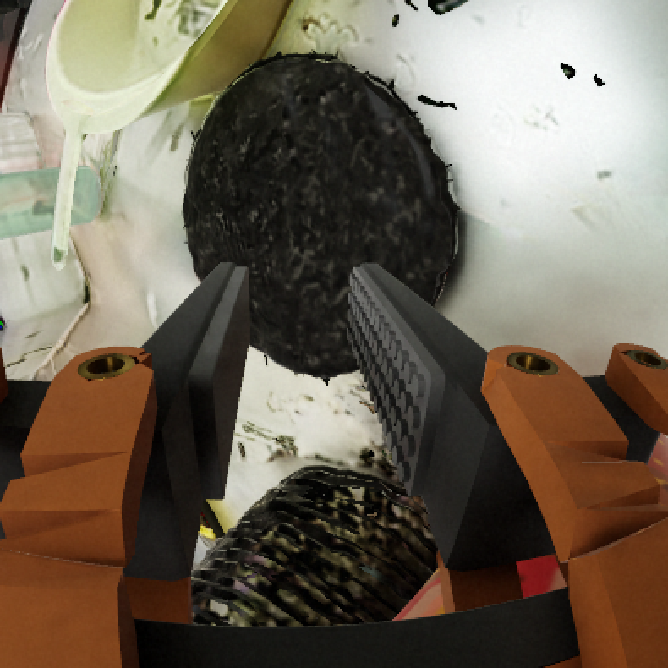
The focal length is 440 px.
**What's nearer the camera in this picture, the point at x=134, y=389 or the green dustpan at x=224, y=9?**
point at x=134, y=389

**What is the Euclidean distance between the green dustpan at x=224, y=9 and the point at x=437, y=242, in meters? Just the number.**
0.181

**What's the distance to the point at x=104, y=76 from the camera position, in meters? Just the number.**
0.285

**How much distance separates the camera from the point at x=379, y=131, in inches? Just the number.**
8.7

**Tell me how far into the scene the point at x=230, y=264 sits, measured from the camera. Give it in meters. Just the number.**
0.105

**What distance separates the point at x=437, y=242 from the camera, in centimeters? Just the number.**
22.4

